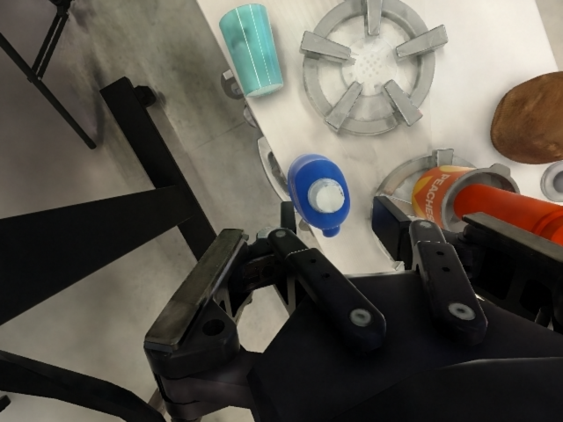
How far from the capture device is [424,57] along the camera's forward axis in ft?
0.928

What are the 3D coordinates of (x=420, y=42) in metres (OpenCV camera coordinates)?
(0.131, -0.158, 0.268)

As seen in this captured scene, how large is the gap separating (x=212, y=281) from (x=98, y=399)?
1.50 inches

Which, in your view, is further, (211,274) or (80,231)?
(80,231)

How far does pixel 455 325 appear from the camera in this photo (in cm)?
6.9

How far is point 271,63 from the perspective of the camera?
0.853 feet

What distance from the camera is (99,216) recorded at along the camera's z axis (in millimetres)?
361

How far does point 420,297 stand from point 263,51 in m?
0.246

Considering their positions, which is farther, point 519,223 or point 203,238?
point 203,238

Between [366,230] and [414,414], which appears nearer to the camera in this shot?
[414,414]

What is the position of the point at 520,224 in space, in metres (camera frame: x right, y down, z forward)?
(0.144, 0.008, 0.173)

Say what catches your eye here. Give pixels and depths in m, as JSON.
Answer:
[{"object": "blue detergent bottle", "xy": [311, 166], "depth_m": 0.219}, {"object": "mint green cup", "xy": [256, 47], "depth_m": 0.253}]

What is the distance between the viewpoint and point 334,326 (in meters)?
0.075

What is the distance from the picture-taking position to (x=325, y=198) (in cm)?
18.8

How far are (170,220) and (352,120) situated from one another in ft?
1.276

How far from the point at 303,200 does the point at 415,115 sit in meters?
0.154

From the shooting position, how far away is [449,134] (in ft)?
1.000

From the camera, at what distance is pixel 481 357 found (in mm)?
67
